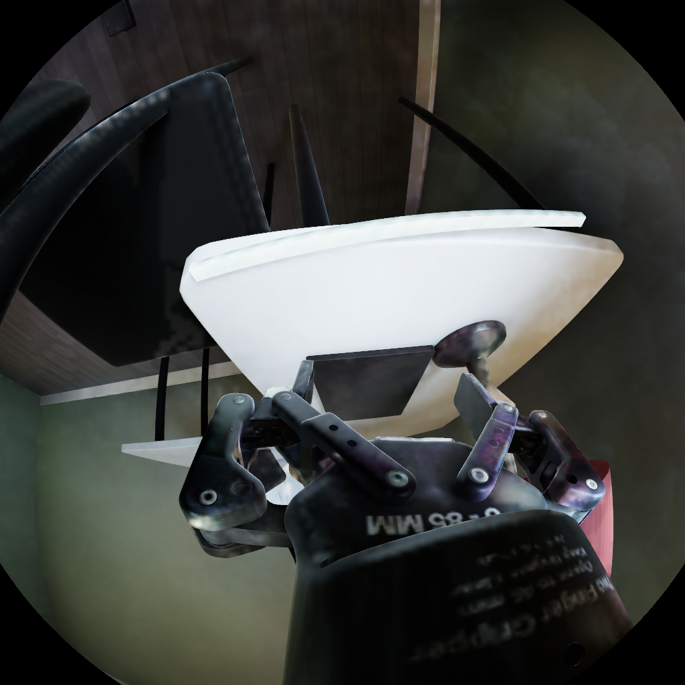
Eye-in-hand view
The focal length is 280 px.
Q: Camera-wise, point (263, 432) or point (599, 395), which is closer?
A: Going with point (263, 432).
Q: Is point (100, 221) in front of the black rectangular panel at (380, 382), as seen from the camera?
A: yes
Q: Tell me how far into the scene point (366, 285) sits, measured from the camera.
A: Approximately 18.0 centimetres.
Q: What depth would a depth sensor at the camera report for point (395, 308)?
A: The camera is 21.0 centimetres from point (395, 308).
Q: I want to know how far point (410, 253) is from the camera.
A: Roughly 16.0 centimetres from the viewpoint.
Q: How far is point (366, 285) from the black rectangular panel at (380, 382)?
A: About 17.6 centimetres.
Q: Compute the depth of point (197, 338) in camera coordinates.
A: Close to 38.1 centimetres.
